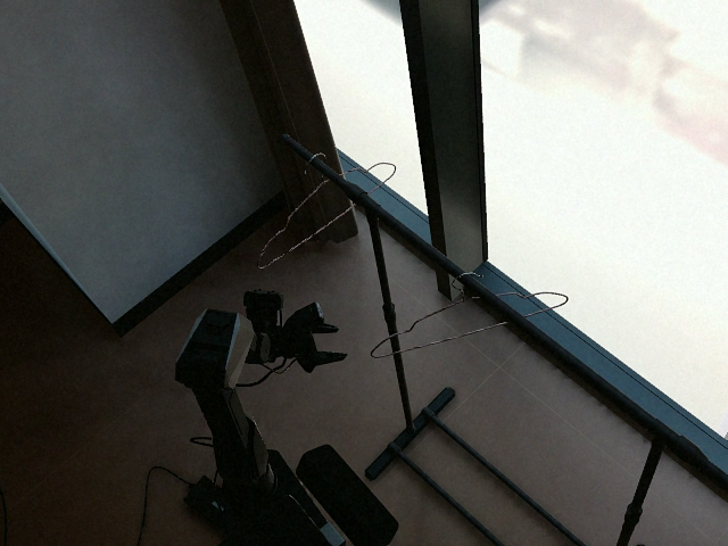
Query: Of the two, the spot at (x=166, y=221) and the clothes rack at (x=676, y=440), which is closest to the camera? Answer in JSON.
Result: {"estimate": "clothes rack at (x=676, y=440)"}
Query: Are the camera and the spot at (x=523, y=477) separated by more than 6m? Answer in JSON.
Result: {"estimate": false}
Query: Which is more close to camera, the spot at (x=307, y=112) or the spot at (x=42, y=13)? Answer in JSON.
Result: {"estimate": "spot at (x=42, y=13)"}
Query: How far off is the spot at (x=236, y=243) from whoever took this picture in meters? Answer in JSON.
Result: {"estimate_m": 3.01}
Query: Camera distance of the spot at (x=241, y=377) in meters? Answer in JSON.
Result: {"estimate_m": 2.72}
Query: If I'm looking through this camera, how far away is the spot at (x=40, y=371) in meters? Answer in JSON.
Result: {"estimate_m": 2.84}
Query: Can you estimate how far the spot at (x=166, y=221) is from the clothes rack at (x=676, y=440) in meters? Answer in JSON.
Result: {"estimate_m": 1.88}
